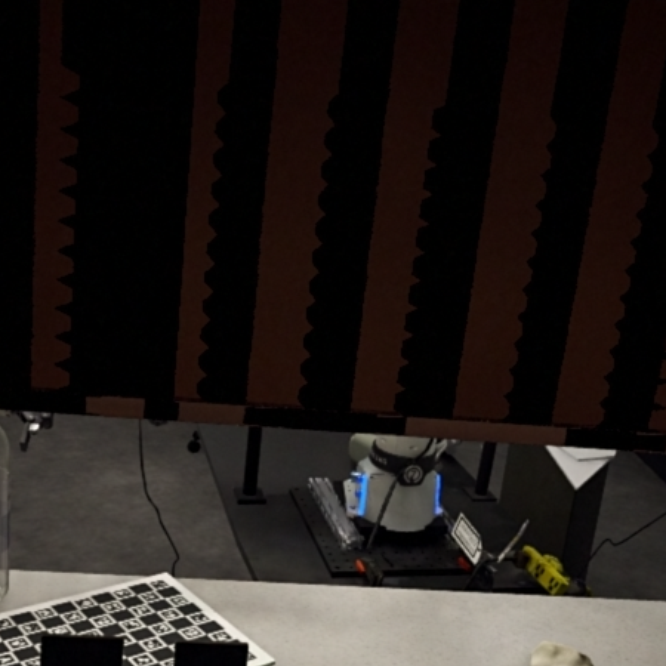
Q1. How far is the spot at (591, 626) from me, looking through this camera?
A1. Looking through the camera, the spot at (591, 626) is about 5 feet away.

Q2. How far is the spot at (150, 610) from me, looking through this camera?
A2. Looking through the camera, the spot at (150, 610) is about 5 feet away.

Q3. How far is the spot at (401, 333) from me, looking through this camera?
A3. Looking through the camera, the spot at (401, 333) is about 3 feet away.

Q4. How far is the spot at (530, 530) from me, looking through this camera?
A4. Looking through the camera, the spot at (530, 530) is about 9 feet away.

